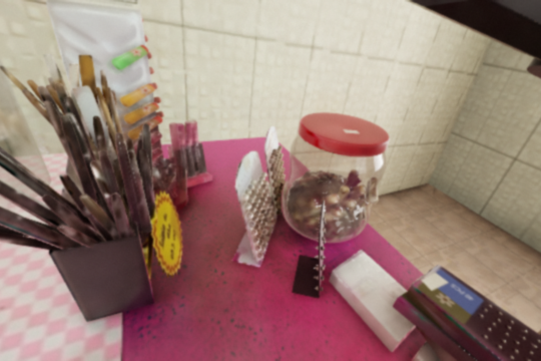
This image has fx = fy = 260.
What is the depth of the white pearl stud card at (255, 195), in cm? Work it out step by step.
Real span ≈ 14.5 cm
Edges: (253, 265), (257, 152)
Span in pixels = √((257 - 253)² + (265 - 152)²) = 113 px
Distance = focal length · real span / span in pixels = 260 · 14.5 / 113 = 33.4 cm
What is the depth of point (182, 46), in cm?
109.8
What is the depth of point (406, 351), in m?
0.258
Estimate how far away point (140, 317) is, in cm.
25.2
